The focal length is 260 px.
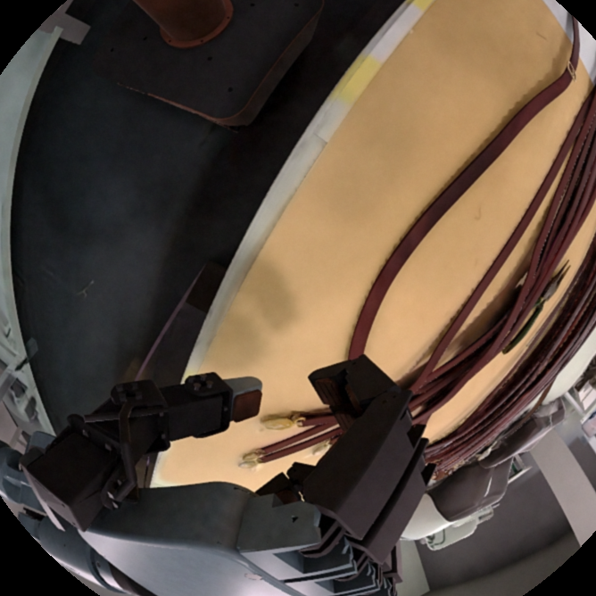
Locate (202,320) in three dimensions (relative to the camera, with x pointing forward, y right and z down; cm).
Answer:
(72.9, -28.4, 6.9)

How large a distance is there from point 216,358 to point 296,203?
0.170 m

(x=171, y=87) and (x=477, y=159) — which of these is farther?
(x=171, y=87)

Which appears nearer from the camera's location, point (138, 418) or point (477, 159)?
point (138, 418)

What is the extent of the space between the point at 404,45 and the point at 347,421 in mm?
268

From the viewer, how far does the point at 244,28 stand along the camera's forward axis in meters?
0.367

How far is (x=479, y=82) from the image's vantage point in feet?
0.414

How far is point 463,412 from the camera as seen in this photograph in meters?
0.382

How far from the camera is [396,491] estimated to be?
0.068 m

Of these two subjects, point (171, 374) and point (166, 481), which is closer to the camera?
point (166, 481)

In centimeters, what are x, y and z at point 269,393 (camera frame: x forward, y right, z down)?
(28.5, -3.3, 11.0)

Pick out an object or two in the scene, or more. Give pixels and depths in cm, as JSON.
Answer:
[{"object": "long maroon strap", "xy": [426, 372], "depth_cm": 27.2}]

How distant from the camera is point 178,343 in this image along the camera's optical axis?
30.25 inches

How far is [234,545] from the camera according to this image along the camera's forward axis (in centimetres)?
4.6

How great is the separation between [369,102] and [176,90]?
582 mm

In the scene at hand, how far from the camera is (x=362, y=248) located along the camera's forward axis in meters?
0.203

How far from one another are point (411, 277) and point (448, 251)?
0.045 m

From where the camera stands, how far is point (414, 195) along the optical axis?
182 mm
